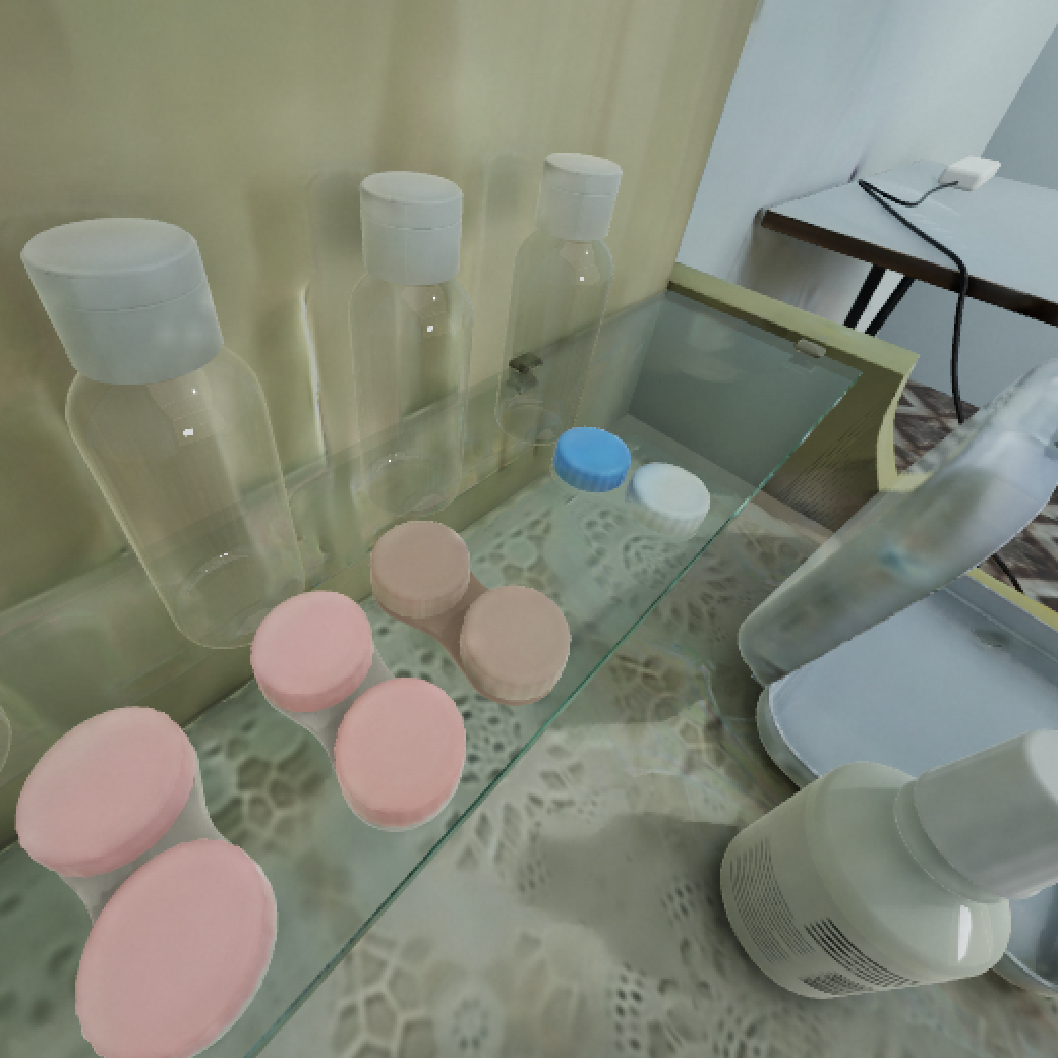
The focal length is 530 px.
how wide the travel bottle near 424,456 is?
The true width of the travel bottle near 424,456 is 3.0 centimeters.
what depth is the white solution bottle near 867,920 at
The distance between the lens and the white solution bottle near 867,920 is 12.4 centimeters.
Not the pixel distance, the real one: how far is the travel bottle near 424,456 from the white solution bottle near 867,920?
The distance from the travel bottle near 424,456 to the white solution bottle near 867,920 is 15.4 centimeters.
What distance separates the travel bottle near 424,456 from the camera?
Measured from the camera, the travel bottle near 424,456 is 14.9 centimeters away.
